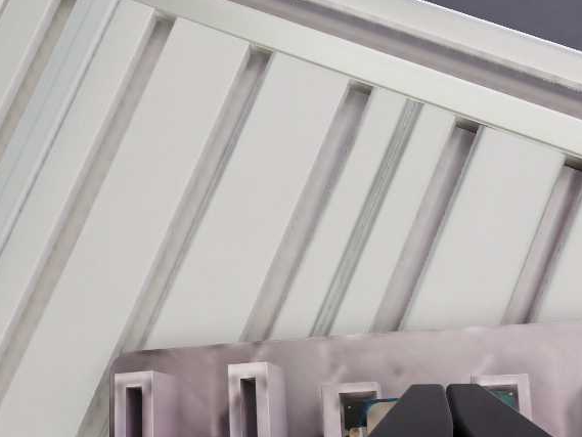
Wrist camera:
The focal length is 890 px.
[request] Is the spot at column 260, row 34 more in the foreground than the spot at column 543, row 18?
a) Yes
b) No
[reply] a)
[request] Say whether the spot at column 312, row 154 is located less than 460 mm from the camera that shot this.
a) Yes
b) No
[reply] a)
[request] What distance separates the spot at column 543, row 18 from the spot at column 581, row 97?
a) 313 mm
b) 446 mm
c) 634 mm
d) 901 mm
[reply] d)
